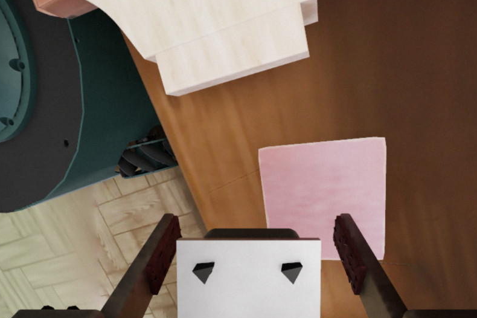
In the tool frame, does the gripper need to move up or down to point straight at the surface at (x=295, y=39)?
up

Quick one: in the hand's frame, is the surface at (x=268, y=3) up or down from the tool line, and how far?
0.106 metres up

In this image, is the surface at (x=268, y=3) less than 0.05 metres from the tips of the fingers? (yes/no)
no

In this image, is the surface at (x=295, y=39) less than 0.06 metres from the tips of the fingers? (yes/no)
no

